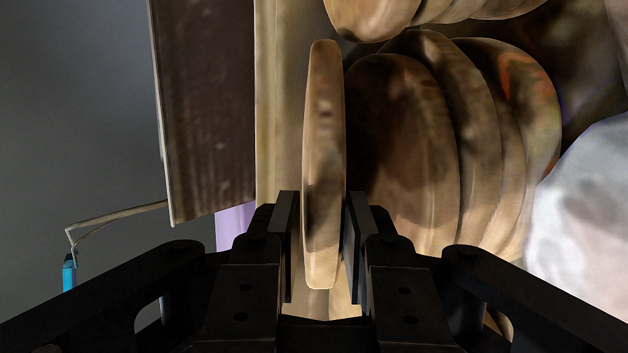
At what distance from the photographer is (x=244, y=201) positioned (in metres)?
0.369

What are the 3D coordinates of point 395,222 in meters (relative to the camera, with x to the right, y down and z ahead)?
(0.031, 0.018, 0.176)

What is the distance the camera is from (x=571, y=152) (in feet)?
0.479

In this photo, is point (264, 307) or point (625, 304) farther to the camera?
point (625, 304)

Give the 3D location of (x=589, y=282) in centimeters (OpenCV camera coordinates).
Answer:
(8.7, 3.4, 14.4)

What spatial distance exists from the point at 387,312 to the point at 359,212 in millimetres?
59

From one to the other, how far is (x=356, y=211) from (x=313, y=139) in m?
0.027

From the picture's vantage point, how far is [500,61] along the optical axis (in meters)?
0.166

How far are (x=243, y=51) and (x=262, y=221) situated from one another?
21.7cm

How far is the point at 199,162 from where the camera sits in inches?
13.33

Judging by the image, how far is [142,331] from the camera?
0.110 metres

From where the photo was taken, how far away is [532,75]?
160 millimetres

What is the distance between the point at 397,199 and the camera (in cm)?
17.2

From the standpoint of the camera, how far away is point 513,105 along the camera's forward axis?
0.529 feet

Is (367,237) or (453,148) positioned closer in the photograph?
(367,237)

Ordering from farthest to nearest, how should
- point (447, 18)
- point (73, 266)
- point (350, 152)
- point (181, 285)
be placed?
point (73, 266) → point (350, 152) → point (447, 18) → point (181, 285)

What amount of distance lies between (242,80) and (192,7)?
6.0cm
